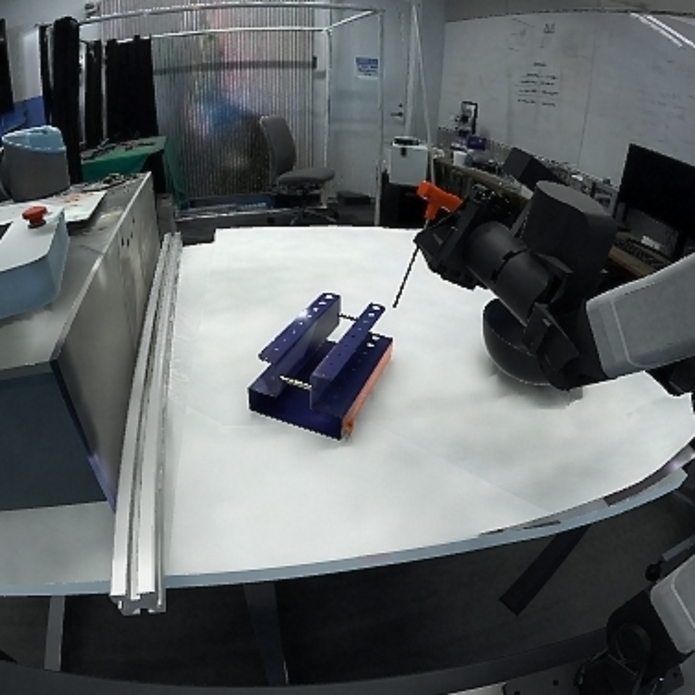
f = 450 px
| the blue perforated rack at (305, 378) depth (from camera) | 59.5 cm |
| the surface at (622, 373) depth (from camera) | 25.8 cm |
| the surface at (515, 671) depth (from camera) | 32.7 cm |
